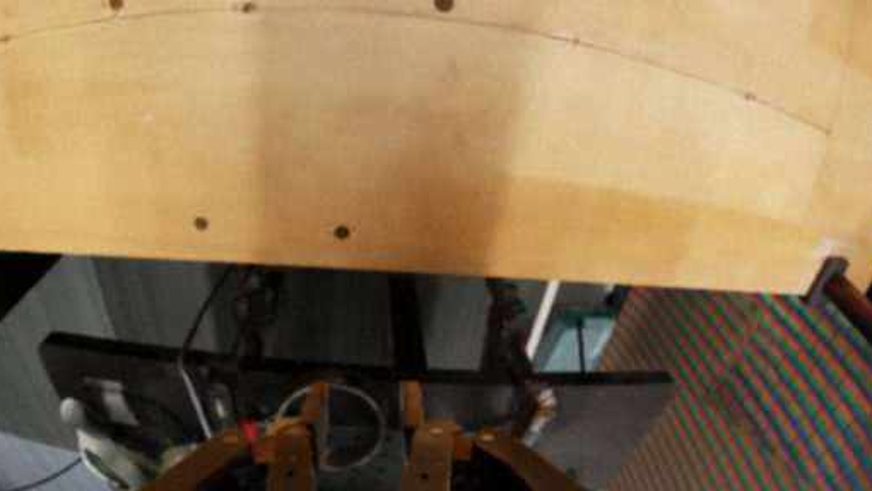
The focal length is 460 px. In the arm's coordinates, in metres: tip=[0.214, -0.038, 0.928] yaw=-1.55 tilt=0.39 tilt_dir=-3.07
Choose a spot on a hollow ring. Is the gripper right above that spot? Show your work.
Hollow ring: pixel (347, 382)
Where the gripper would land: (364, 61)
Offset right in the picture ~ -0.012 m
Offset up in the picture ~ -0.095 m
Picture right, in the arm's axes = (cos(yaw), sin(yaw)) = (cos(-1.55), sin(-1.55)) = (0.021, -1.000)
Picture up, in the arm's axes = (-sin(yaw), cos(yaw)) = (1.000, 0.021)
Move = offset right * picture right + offset up * picture up = -0.012 * (0.021, -1.000) + (-0.095) * (1.000, 0.021) = (-0.095, 0.010) m
Goal = tip + move = (0.214, -0.038) + (-0.095, 0.010) = (0.119, -0.028) m
Distance to move = sqrt((-0.095)**2 + 0.010**2) = 0.096 m
Lined up (within 0.02 m)? 0.096 >= 0.02, so no
